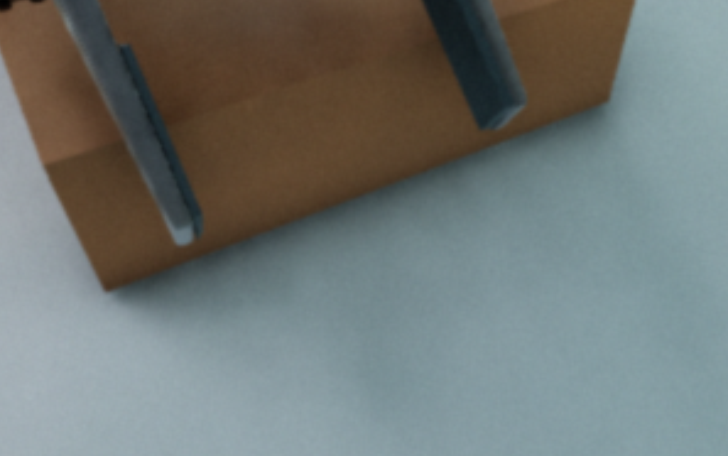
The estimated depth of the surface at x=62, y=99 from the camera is 24.0 centimeters.
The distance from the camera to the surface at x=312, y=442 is 24.1 centimeters.
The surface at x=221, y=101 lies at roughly 23.8 centimeters from the camera.
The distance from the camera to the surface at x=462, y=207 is 28.8 centimeters.
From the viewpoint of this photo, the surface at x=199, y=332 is 26.4 centimeters away.
